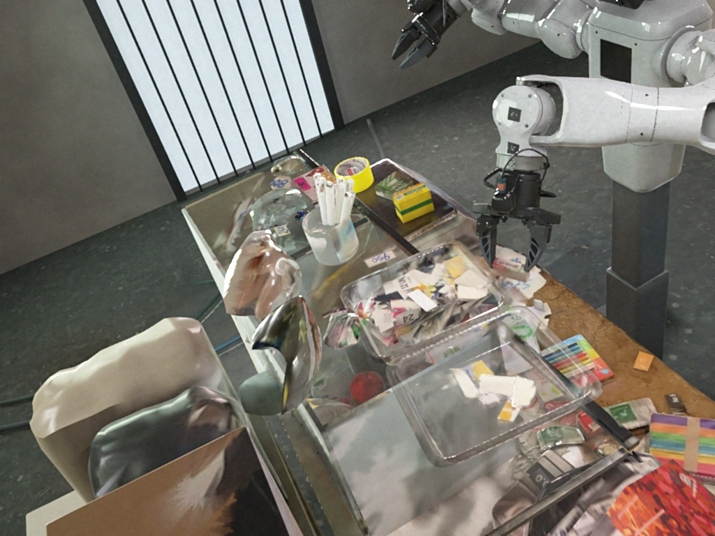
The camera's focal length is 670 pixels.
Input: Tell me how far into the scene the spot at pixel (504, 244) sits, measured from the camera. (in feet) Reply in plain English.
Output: 10 feet from the camera.
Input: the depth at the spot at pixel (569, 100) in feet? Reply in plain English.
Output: It's 3 feet away.
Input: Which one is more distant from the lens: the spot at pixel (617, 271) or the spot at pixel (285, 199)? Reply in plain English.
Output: The spot at pixel (617, 271) sits farther back.
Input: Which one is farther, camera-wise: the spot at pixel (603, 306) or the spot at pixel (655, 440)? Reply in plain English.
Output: The farther one is the spot at pixel (603, 306).
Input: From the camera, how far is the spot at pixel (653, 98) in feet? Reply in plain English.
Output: Roughly 3 feet from the viewpoint.
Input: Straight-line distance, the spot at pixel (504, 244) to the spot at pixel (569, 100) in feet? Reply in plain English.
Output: roughly 7 feet
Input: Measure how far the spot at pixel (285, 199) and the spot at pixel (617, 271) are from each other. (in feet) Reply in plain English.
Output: It comes to 3 feet.
